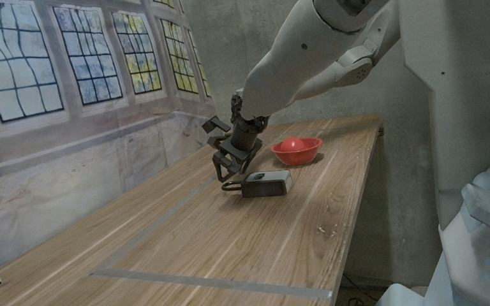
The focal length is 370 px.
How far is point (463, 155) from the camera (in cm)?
92.5
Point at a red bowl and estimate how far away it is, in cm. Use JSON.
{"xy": [303, 156], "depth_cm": 110.1}
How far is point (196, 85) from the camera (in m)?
1.657
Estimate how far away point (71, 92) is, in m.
1.011
